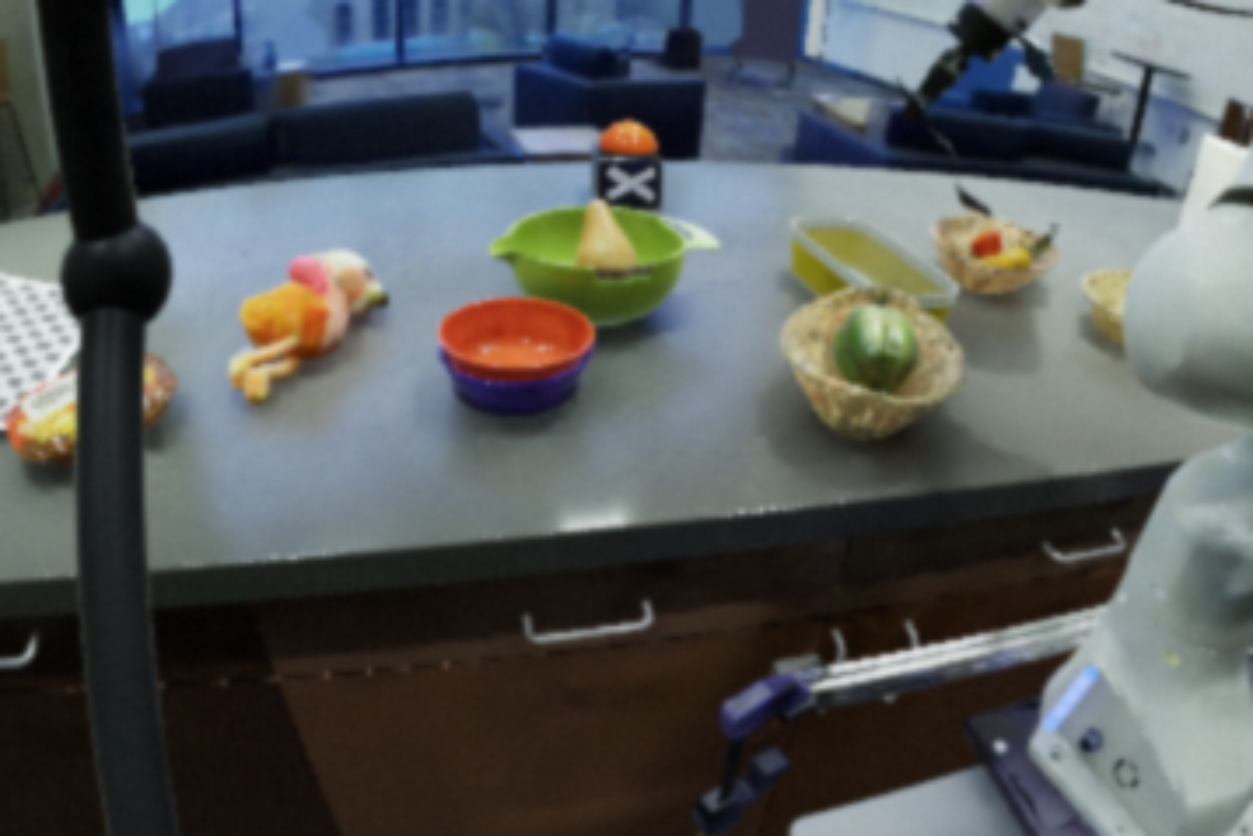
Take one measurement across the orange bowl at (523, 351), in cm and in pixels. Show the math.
Real size ≈ 13.8 cm
Edge pixels: (438, 339), (591, 339)
Size in pixels = 591 − 438 = 153 px
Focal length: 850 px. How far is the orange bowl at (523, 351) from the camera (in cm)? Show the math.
Depth = focal length × real size / size in pixels = 850 × 13.8 / 153 = 76.7 cm
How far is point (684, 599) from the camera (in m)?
0.711
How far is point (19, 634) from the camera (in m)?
0.573
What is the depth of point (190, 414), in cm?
70.8
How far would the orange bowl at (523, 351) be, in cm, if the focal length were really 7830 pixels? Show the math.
Depth = focal length × real size / size in pixels = 7830 × 13.8 / 153 = 706.2 cm
